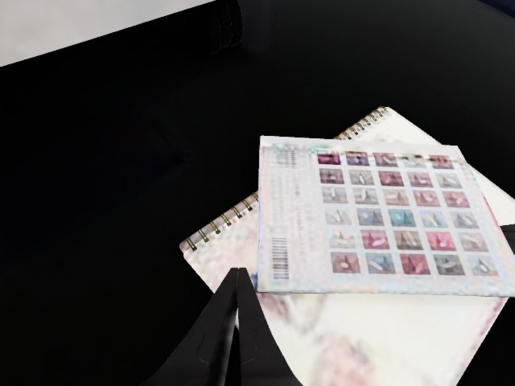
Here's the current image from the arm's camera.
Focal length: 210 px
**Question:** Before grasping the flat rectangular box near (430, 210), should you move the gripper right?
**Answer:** yes

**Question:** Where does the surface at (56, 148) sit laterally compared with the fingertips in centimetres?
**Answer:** left 15 cm

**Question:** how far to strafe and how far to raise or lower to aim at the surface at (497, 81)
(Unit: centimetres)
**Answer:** right 27 cm, then up 10 cm

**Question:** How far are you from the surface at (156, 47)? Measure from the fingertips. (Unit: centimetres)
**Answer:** 25 cm

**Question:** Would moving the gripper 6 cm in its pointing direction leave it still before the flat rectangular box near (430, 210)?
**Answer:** no

